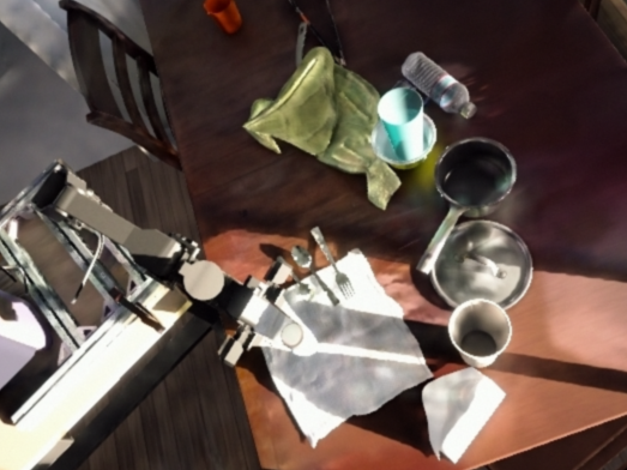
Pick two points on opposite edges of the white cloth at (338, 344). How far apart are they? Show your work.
Actual size ≈ 29.5 cm
Endpoints: (274, 383), (401, 307)
Size in the image = √((401 − 274)² + (383 − 307)²) = 148 px
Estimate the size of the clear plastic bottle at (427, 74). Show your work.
Actual size ≈ 17.0 cm
Endpoints: (407, 58), (464, 106)
Size in the image = √((464 − 407)² + (106 − 58)²) = 75 px
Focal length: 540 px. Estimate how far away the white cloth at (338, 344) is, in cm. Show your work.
Depth = focal length × actual size ÷ size in the image = 540 × 29.5 ÷ 148 = 107.6 cm
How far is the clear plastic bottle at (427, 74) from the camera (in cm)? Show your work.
Depth = focal length × actual size ÷ size in the image = 540 × 17.0 ÷ 75 = 122.4 cm
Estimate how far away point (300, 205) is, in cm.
121.6
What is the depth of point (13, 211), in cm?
136.3
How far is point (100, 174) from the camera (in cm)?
239.3
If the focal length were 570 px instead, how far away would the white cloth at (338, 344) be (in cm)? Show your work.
Depth = focal length × actual size ÷ size in the image = 570 × 29.5 ÷ 148 = 113.6 cm
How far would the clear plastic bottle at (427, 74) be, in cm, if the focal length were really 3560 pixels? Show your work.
Depth = focal length × actual size ÷ size in the image = 3560 × 17.0 ÷ 75 = 806.9 cm
